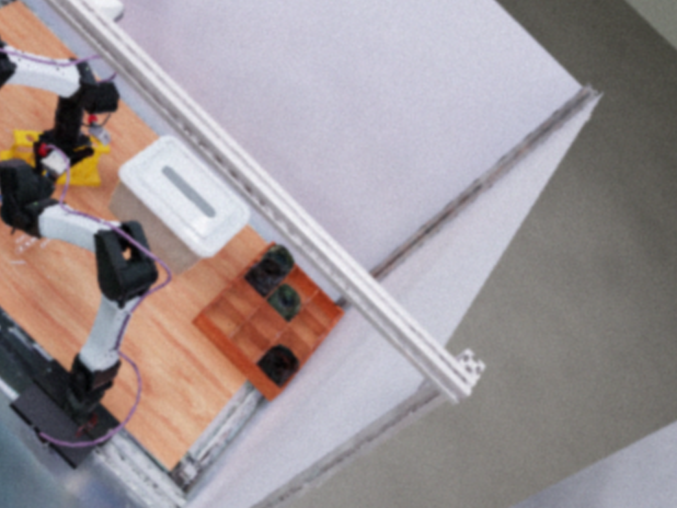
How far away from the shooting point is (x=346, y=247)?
251.5 cm

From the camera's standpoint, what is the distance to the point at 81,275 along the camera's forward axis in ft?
7.167

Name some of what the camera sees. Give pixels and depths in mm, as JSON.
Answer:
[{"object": "white lidded storage box", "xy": [205, 230], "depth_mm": 2251}, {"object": "wooden compartment tray", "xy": [241, 328], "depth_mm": 2356}]

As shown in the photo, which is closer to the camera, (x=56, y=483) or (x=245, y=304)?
(x=56, y=483)

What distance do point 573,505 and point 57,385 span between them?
129.7 cm

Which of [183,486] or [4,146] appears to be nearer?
[183,486]

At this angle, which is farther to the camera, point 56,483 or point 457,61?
point 457,61

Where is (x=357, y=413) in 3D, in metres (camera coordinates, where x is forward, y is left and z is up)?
(1.411, -0.027, -0.227)

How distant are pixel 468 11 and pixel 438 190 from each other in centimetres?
44.1

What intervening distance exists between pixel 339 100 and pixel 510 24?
18.04 inches

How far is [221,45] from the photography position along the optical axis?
7.761ft

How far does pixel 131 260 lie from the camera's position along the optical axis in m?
1.764

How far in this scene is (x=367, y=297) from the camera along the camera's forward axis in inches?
45.18

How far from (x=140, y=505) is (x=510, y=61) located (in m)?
1.191

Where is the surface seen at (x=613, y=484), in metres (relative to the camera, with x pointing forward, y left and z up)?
(2.385, -0.654, -0.549)

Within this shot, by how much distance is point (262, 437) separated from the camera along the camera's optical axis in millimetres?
1981

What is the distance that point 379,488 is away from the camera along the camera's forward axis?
132.62 inches

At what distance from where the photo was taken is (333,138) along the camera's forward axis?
2364 millimetres
